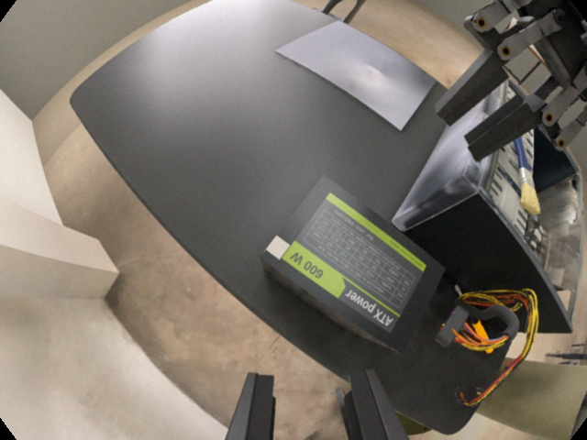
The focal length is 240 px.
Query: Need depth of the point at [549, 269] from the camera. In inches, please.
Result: I'd say 11.4 inches.
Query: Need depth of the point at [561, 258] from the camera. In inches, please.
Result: I'd say 10.5 inches.
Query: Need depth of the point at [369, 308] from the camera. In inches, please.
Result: I'd say 7.1 inches.
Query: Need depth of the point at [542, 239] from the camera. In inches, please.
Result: I'd say 13.8 inches.
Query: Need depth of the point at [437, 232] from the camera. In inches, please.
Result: I'd say 11.7 inches.
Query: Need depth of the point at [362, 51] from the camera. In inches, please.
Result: I'd say 19.5 inches.
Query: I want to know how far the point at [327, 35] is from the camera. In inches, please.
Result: It's 19.8 inches away.
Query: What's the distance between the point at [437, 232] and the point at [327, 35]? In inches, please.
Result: About 21.6 inches, straight-line.
